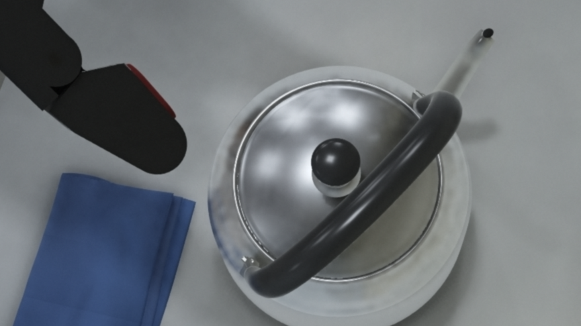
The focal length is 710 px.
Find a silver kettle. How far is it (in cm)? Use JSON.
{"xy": [289, 272], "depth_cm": 31.3}
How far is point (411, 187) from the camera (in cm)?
37.5
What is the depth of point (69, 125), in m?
0.285
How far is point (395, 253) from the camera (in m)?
0.375
